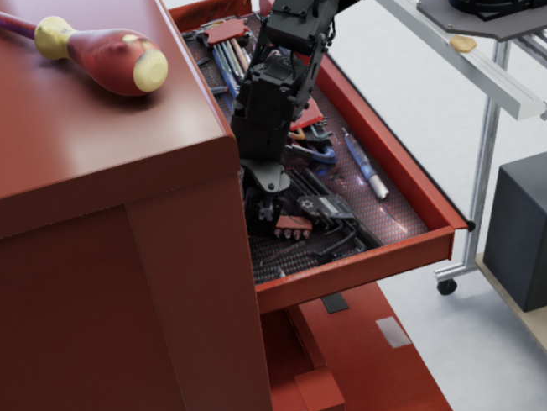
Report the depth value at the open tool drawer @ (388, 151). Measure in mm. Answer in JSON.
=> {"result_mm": 666}
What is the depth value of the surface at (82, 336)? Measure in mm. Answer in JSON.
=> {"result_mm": 467}
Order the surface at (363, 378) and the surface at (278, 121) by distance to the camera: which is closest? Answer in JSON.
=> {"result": "surface at (278, 121)"}
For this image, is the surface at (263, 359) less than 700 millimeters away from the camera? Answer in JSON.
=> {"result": true}
